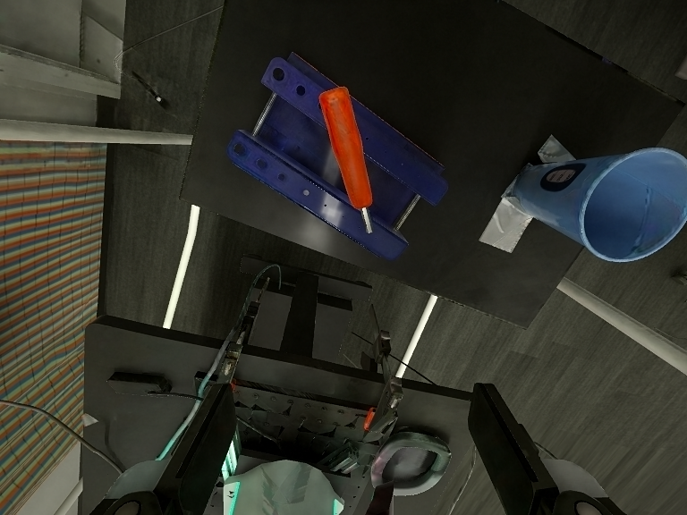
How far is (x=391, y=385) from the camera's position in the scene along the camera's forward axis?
1.376 feet

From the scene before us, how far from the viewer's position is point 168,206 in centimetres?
133.2

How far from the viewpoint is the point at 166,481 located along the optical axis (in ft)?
0.25

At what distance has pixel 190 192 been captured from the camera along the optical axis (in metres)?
0.37

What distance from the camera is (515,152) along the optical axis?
1.179ft

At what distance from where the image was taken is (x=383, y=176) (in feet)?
1.19

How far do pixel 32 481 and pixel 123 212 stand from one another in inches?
45.64

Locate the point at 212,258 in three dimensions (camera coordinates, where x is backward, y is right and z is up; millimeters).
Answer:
(-1420, -604, -6)

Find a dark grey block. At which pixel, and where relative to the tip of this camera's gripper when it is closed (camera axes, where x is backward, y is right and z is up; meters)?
[120, 384], offset (-0.296, -0.309, -0.125)

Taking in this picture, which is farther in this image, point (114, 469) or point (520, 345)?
point (520, 345)

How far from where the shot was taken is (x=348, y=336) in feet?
5.19

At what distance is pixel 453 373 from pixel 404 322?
0.44 meters

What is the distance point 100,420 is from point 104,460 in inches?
3.41

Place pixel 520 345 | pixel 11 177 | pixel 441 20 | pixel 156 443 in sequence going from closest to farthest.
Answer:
pixel 441 20 → pixel 156 443 → pixel 11 177 → pixel 520 345

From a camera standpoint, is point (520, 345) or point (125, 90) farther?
point (520, 345)

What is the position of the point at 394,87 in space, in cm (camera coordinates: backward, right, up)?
(-33.3, 5.5, 18.4)

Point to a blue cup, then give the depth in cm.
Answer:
(614,198), 30.5 cm

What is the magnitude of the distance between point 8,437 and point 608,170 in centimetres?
173.5

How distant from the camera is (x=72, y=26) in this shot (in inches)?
41.69
